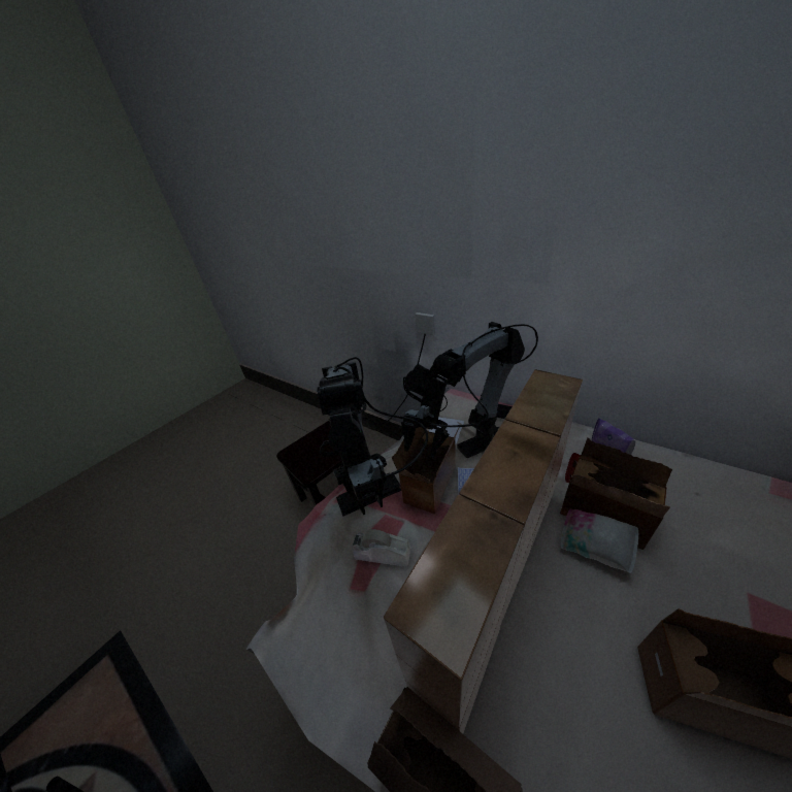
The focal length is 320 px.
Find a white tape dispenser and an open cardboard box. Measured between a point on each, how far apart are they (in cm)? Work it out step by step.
White tape dispenser: at (400, 549), depth ≈ 89.7 cm
Open cardboard box: at (744, 698), depth ≈ 60.0 cm
Offset in the image plane ≈ 64.8 cm
Depth offset = 89.7 − 60.0 = 29.7 cm
Straight-line distance = √(offset in the image plane² + depth offset²) = √(64.8² + 29.7²) = 71.3 cm
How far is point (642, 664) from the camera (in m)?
0.649
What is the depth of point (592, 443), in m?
0.898
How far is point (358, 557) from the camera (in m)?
0.890
